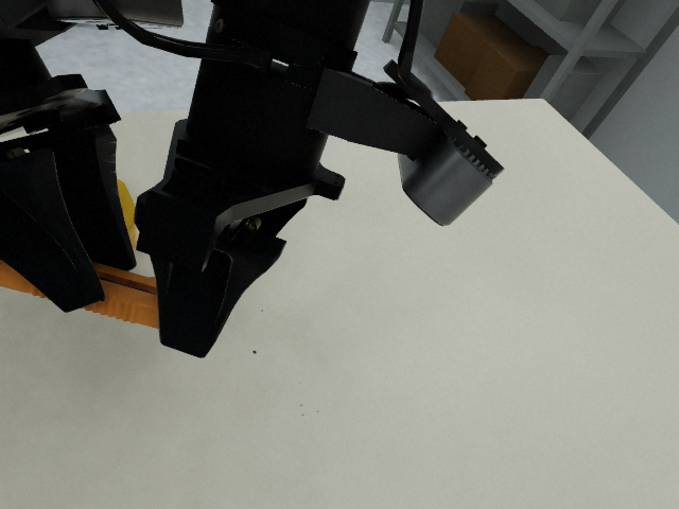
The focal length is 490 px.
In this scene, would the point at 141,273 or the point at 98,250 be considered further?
the point at 141,273

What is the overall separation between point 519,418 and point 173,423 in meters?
0.238

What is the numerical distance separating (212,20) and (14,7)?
0.076m

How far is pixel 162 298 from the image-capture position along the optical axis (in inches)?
7.95

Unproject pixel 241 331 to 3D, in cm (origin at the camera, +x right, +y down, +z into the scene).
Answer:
(-6.8, 5.3, 33.7)

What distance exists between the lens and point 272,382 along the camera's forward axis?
0.319m

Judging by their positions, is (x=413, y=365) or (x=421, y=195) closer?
(x=421, y=195)

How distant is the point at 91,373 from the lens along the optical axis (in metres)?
0.292

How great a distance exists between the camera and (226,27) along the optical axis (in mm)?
169

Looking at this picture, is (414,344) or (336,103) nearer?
(336,103)

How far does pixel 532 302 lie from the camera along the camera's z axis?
0.434m

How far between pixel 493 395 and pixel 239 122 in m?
0.281

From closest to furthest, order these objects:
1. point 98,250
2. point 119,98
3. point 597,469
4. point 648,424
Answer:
point 98,250
point 597,469
point 648,424
point 119,98

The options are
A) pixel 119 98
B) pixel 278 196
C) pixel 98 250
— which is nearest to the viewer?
pixel 278 196

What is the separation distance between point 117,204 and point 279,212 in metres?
0.085

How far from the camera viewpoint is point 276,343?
339 mm

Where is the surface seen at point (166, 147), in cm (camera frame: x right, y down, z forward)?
(-15.6, -9.6, 43.6)

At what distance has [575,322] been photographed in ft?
1.417

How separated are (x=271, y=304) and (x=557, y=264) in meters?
0.292

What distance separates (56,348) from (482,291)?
1.068 ft

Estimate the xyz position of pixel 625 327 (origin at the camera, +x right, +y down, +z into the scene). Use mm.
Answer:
(262, 67, 446)

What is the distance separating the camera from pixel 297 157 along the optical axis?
0.618ft

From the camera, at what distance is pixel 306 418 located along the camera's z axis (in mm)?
309
